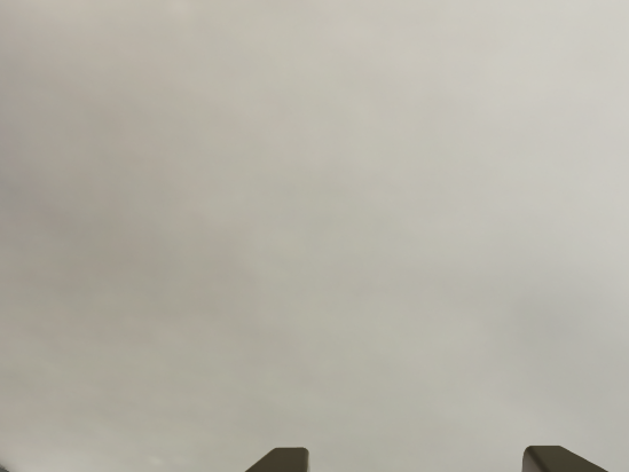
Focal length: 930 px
(1) Estimate the extra distance from the camera to the surface at <12, 437> compared with the surface at <136, 204>. Tell me briefly.
Solution: The range offset of the surface at <12, 437> beyond the surface at <136, 204> is 9.4 cm.
(2) What is the depth value of the surface at <307, 416>? Tell me briefly.
Solution: The distance between the lens and the surface at <307, 416> is 34.5 cm.
(3) What distance is the surface at <366, 36> from the camera at? Tell me briefly.
Solution: Seen from the camera, the surface at <366, 36> lies at a depth of 23.8 cm.
